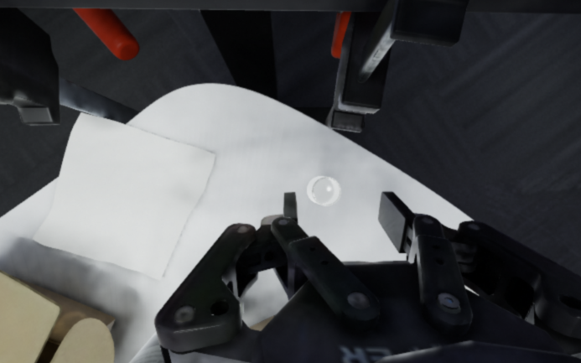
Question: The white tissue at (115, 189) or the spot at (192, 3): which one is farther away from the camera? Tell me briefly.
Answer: The white tissue at (115, 189) is further away.

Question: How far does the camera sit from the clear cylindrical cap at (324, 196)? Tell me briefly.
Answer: I'd say 19.5 cm.

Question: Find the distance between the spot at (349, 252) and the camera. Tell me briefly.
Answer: Approximately 23.1 cm.

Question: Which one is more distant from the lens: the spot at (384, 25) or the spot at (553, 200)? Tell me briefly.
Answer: Probably the spot at (553, 200).

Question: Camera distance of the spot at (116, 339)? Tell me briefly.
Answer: I'd estimate 22.7 cm.

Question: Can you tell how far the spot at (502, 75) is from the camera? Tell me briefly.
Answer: The depth is 96.5 cm.

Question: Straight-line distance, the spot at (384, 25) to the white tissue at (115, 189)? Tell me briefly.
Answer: I get 23.2 cm.

